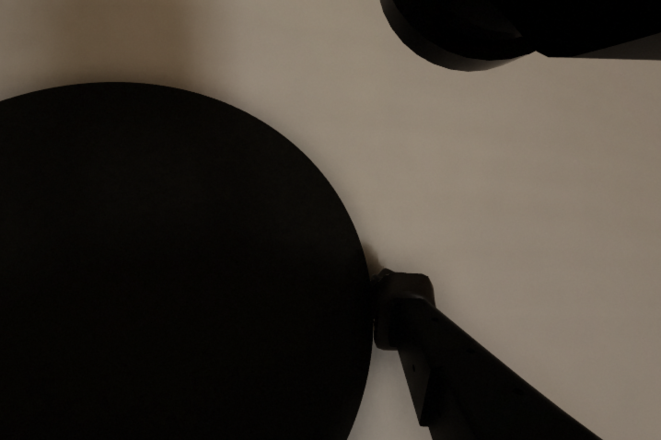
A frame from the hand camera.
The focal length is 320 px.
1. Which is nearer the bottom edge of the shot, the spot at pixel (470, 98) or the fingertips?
the fingertips
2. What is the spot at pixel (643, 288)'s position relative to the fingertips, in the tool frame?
133mm right / 23mm down / 26mm forward
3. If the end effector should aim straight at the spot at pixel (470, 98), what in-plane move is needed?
62mm right / 47mm up
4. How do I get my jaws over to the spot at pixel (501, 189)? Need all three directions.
69mm right / 16mm up / 36mm forward
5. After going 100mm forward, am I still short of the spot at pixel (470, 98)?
nope
